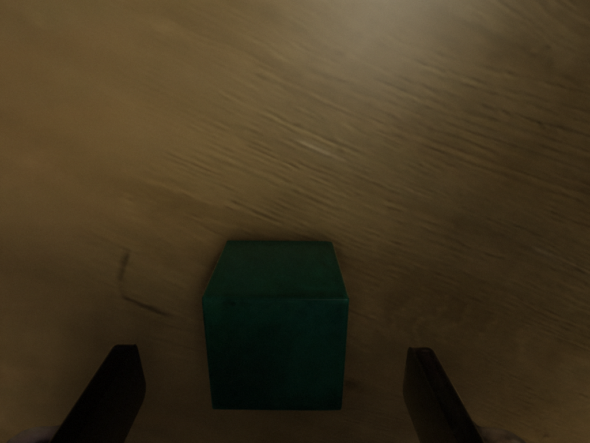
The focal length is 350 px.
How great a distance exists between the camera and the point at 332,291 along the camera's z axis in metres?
0.120

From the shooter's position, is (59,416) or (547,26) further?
(59,416)

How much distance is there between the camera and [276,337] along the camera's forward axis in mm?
121

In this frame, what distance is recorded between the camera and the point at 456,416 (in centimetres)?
8.5

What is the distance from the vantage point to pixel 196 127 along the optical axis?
5.76 inches

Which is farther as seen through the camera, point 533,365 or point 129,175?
point 533,365

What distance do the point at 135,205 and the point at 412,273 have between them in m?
0.135

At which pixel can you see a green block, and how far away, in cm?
(282, 322), 11.9 cm

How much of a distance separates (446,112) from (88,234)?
0.169m

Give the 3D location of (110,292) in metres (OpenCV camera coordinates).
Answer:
(-0.092, 0.036, 0.173)

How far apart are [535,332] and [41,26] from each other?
26.5cm

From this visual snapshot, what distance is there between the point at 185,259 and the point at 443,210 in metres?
0.123

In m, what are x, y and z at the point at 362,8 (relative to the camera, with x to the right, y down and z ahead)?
(0.025, -0.081, 0.132)

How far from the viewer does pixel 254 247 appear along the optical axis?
155mm

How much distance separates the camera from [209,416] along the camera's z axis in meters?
0.202

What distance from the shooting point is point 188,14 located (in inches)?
5.21

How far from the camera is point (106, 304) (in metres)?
0.176

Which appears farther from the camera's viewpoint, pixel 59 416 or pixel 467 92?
pixel 59 416
